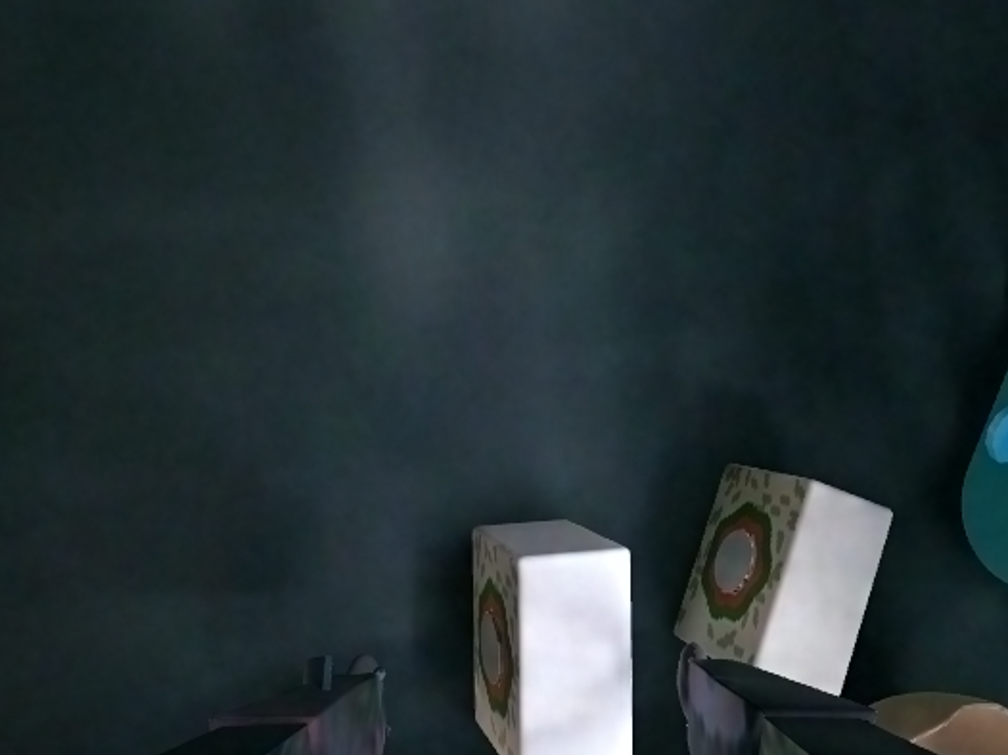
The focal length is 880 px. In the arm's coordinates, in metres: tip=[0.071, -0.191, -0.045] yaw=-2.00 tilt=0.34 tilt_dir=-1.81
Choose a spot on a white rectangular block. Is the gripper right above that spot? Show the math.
White rectangular block: pixel (568, 721)
Spot straight below the gripper: (524, 683)
Offset right in the picture: about 0.007 m
Offset up in the picture: about -0.007 m
Picture right, in the arm's axes = (cos(yaw), sin(yaw)) = (cos(-2.00), sin(-2.00)) = (-0.416, -0.909)
Picture up, in the arm's axes = (-sin(yaw), cos(yaw)) = (0.909, -0.416)
Move = offset right * picture right + offset up * picture up = 0.007 * (-0.416, -0.909) + (-0.007) * (0.909, -0.416) = (-0.009, -0.003) m
New position = tip + move = (0.071, -0.191) + (-0.009, -0.003) = (0.062, -0.194) m
Length of the move = sqrt((-0.009)^2 + (-0.003)^2) = 0.009 m
Lined up (within 0.02 m)? 0.009 < 0.02, so yes
